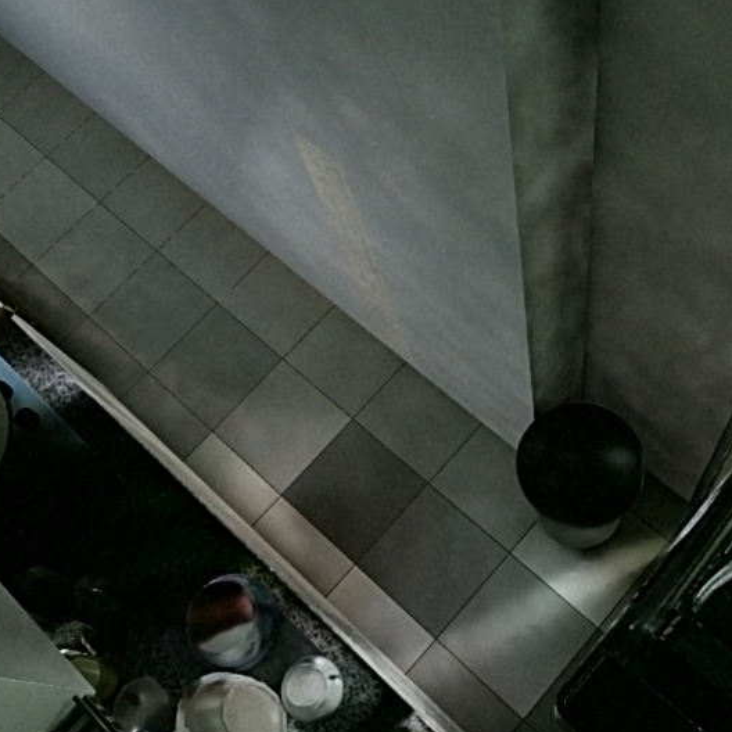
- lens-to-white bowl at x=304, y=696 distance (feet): 6
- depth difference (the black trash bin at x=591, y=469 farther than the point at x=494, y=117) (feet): 3
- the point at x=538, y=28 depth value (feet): 4
